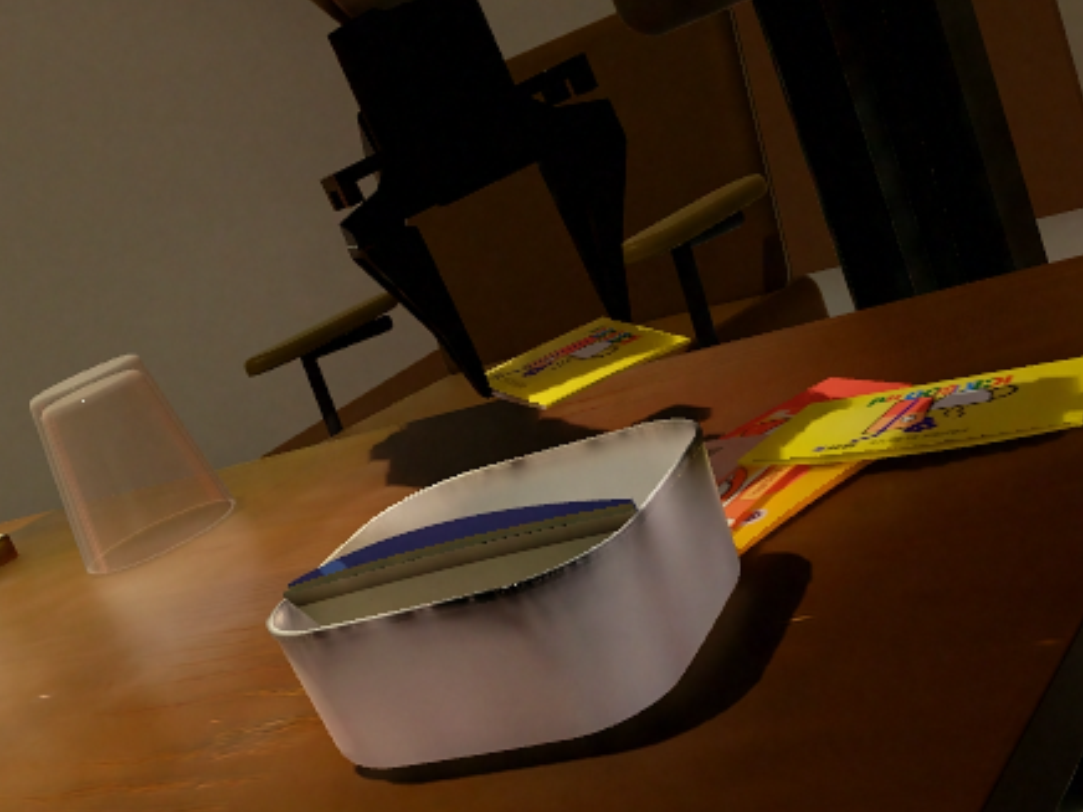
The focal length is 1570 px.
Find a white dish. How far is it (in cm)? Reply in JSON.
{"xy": [627, 619], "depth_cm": 42.4}
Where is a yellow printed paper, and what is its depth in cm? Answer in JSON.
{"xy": [517, 381], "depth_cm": 59.0}
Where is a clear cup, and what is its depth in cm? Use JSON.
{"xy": [108, 480], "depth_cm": 87.9}
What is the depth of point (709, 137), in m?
1.981
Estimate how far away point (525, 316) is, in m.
2.237
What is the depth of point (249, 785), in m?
0.508
